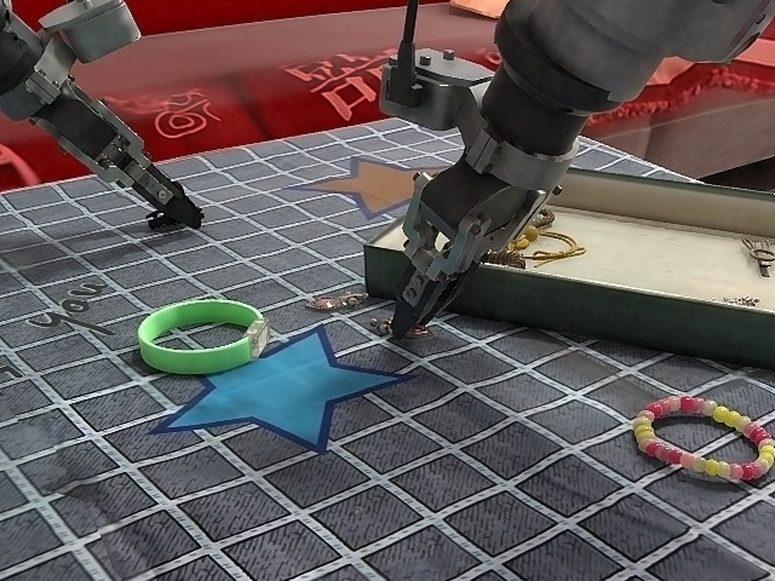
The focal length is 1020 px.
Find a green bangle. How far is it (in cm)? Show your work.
Pixel: (234, 311)
Endpoints: (138, 337), (270, 337)
Size in pixels = 270 - 138 = 132 px
Actual size ≈ 7.2 cm
Distance from the camera = focal length × actual size / size in pixels = 1020 × 7.2 / 132 = 55.6 cm
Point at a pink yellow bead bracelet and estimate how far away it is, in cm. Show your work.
Pixel: (646, 416)
Endpoints: (637, 417), (774, 454)
Size in pixels = √((774 - 637)² + (454 - 417)²) = 142 px
Actual size ≈ 6.8 cm
Distance from the camera = focal length × actual size / size in pixels = 1020 × 6.8 / 142 = 48.8 cm
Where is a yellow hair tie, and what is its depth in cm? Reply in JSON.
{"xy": [518, 245], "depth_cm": 70.6}
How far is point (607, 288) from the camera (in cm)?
57.9
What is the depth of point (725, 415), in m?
0.512
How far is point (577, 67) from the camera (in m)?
0.441
